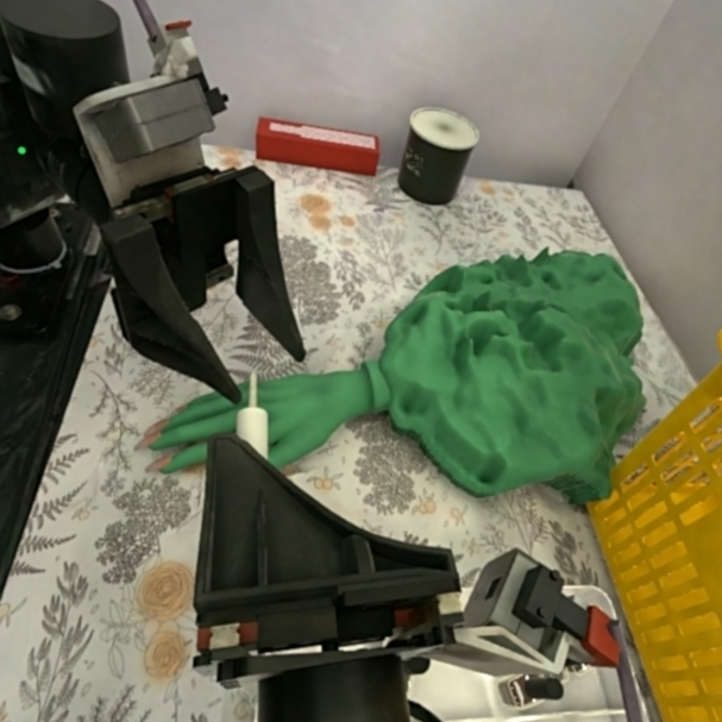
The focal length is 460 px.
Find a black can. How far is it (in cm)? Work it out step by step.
Location: (426, 169)
Opposite edges: (400, 160), (462, 178)
Apparent span = sqrt((462 - 400)**2 + (178 - 160)**2) = 65 px
Physical span ~ 9.8 cm
Depth = focal length * physical span / apparent span = 460 * 9.8 / 65 = 69.4 cm
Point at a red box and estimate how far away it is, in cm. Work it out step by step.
Location: (362, 150)
Opposite edges: (255, 137), (379, 158)
Apparent span = sqrt((379 - 255)**2 + (158 - 137)**2) = 126 px
Physical span ~ 18.3 cm
Depth = focal length * physical span / apparent span = 460 * 18.3 / 126 = 66.8 cm
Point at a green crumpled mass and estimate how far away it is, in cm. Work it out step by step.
Location: (554, 337)
Opposite edges: (361, 362), (640, 380)
Apparent span = sqrt((640 - 361)**2 + (380 - 362)**2) = 280 px
Physical span ~ 28.3 cm
Depth = focal length * physical span / apparent span = 460 * 28.3 / 280 = 46.5 cm
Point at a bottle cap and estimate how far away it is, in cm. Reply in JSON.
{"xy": [253, 422], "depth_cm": 23.5}
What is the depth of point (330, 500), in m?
0.411
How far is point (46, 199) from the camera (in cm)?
41.9
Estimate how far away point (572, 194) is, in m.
0.819
